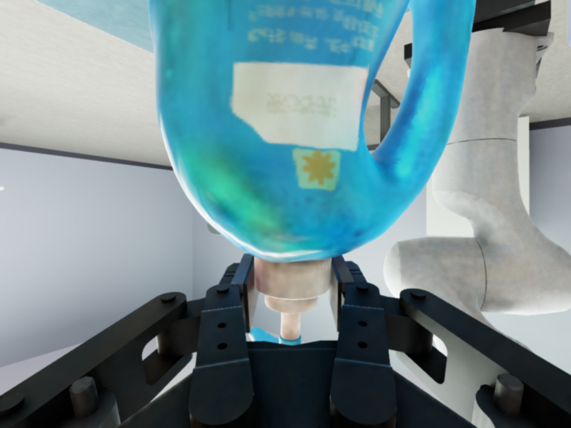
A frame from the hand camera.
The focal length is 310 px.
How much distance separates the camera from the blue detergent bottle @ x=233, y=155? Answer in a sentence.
I'd say 10.2 cm.
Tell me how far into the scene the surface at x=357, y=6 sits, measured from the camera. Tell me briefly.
Roughly 10.1 cm from the viewpoint.
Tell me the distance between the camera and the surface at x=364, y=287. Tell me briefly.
Close to 11.0 cm.
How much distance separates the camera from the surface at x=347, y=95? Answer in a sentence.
It's 10.8 cm away.
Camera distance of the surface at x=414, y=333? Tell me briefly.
Maybe 10.4 cm.
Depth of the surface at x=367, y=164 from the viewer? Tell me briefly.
11.7 cm.
